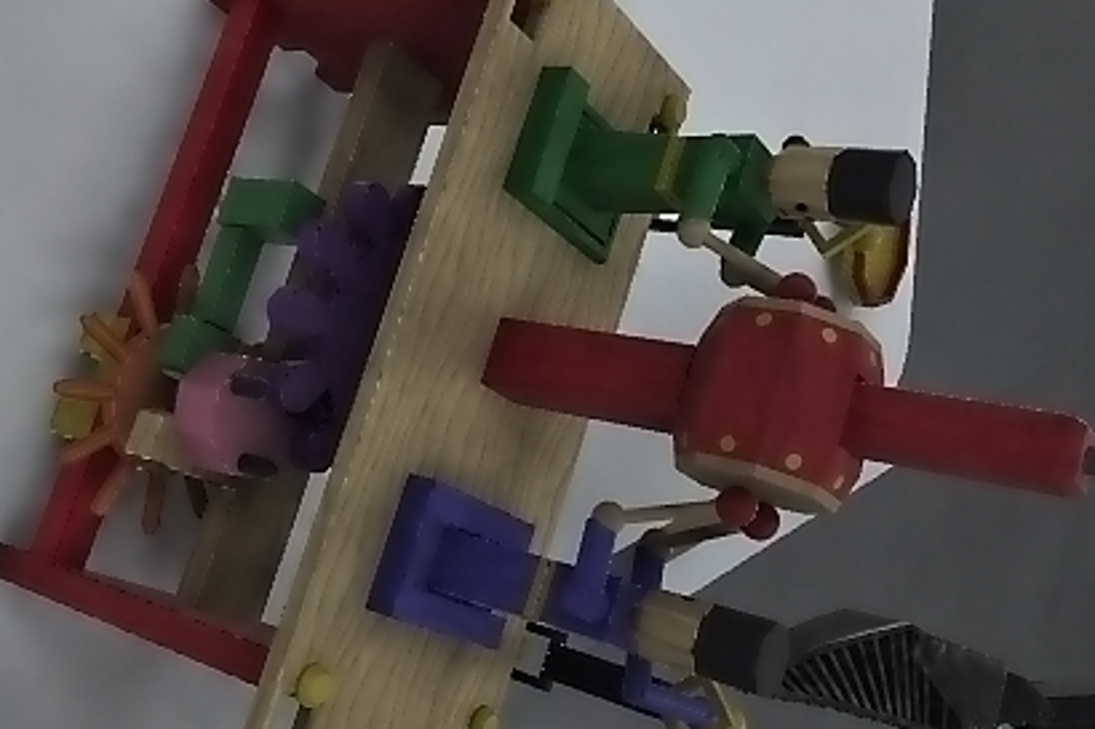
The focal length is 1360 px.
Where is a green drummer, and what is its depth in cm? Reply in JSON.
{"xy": [735, 190], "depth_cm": 28.0}
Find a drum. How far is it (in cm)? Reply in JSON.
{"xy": [775, 388], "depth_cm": 25.1}
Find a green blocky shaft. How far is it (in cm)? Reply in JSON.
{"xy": [228, 287], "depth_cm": 32.0}
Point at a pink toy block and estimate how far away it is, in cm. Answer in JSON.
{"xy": [217, 431], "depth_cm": 30.3}
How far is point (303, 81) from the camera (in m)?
0.399
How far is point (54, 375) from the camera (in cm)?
34.8
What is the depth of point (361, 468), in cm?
27.7
